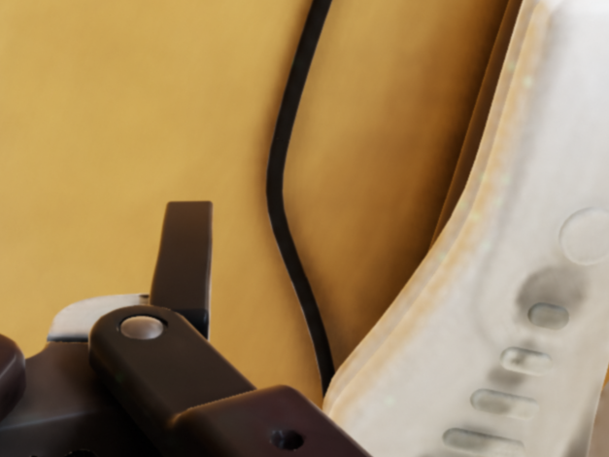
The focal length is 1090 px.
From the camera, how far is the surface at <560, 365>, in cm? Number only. 26.4
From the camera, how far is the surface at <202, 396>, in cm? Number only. 10.7
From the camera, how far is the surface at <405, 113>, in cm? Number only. 28.4
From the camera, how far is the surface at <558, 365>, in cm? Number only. 26.4
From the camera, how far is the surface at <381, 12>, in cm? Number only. 27.0
